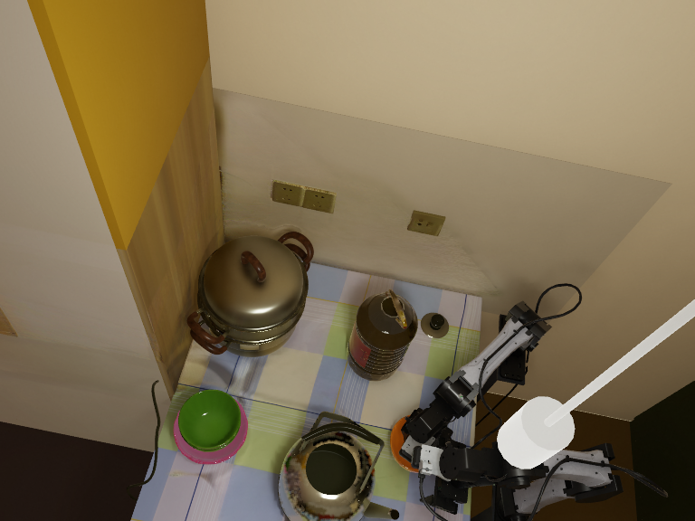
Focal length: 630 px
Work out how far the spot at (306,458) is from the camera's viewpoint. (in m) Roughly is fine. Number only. 1.4
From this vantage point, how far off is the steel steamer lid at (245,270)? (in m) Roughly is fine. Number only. 1.6
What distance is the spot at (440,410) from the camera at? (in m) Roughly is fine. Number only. 1.4
